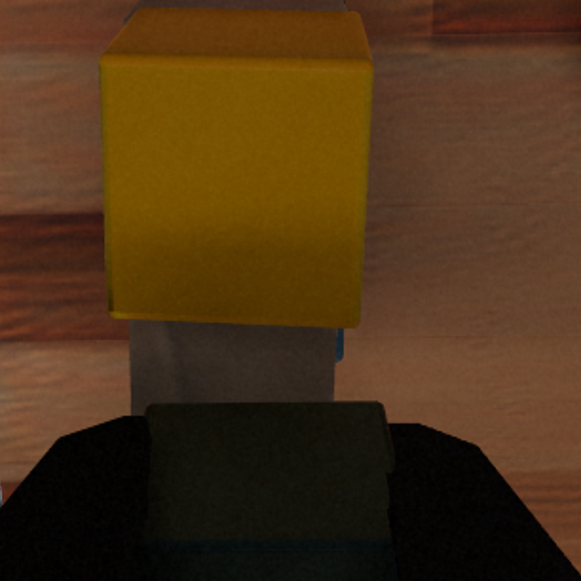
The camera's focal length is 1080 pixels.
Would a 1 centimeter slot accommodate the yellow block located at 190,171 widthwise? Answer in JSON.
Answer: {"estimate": false}
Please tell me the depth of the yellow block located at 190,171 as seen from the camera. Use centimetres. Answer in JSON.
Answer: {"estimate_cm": 11.4}
